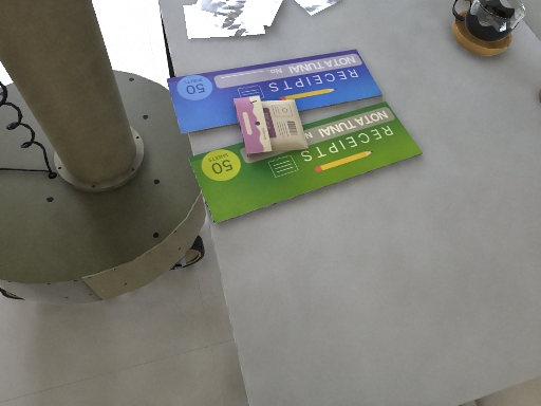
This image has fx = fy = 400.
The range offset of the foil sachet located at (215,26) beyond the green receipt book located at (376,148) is 7.9 cm.
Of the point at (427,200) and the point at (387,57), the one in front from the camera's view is the point at (427,200).
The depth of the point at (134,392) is 99.2 cm.
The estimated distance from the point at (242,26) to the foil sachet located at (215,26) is 4.1 cm.
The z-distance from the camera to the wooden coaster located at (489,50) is 60.8 cm.
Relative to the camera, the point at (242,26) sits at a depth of 59.1 cm.
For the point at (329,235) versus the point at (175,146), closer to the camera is the point at (329,235).
